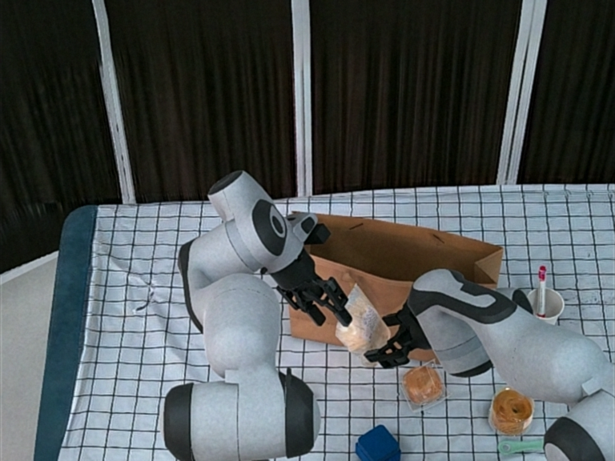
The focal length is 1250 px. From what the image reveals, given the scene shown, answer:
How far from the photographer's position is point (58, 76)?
283.6 cm

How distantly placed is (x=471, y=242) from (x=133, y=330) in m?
0.732

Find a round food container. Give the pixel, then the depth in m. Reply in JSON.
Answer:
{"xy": [505, 414], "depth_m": 2.392}

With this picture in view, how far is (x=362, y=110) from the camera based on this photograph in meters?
2.960

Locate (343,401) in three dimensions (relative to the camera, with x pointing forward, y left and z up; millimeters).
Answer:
(2495, -71, -341)

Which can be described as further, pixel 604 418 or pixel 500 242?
pixel 500 242

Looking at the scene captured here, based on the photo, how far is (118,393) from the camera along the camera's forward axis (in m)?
2.516

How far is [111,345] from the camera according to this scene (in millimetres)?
2589

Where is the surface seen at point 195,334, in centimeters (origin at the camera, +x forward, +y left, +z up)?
(260.0, 23.2, -21.5)

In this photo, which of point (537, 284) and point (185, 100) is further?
point (185, 100)

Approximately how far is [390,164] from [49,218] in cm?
88.7

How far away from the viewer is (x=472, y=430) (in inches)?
96.29

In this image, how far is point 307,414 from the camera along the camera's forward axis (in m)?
1.676

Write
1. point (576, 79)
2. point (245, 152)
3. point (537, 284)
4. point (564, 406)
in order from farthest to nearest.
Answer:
point (245, 152) > point (576, 79) > point (537, 284) > point (564, 406)

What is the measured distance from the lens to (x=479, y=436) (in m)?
2.438

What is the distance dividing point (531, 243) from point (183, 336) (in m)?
0.774

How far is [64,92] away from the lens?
2.887 m

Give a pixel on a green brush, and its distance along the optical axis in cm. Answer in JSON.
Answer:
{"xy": [517, 444], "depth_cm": 242.0}

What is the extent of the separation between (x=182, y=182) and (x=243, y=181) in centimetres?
126.7

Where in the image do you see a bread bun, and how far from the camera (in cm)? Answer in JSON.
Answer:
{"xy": [432, 387], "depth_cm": 245.2}
